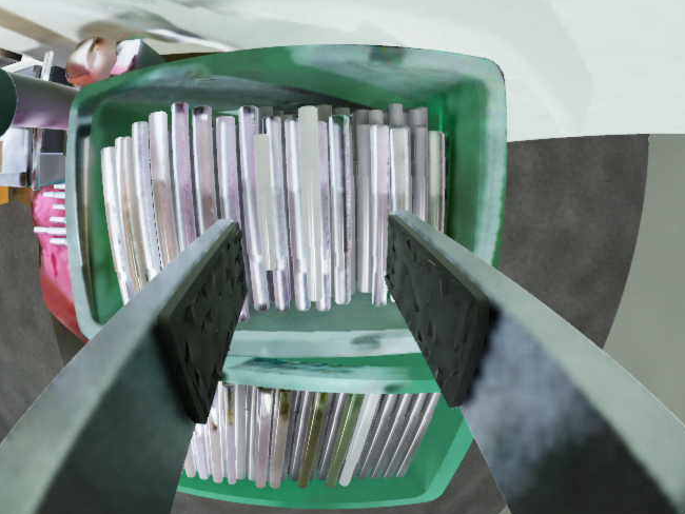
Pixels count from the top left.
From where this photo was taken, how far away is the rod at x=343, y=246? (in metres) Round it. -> The rod at x=343, y=246 sits about 0.21 m away.
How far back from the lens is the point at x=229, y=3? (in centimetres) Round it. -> Around 17 cm.
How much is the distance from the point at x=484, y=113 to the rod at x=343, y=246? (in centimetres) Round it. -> Roughly 13 cm.
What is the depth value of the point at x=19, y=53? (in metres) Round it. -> Its depth is about 0.16 m.
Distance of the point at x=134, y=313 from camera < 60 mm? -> Yes
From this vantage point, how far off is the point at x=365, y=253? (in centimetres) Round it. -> Maybe 23 cm.
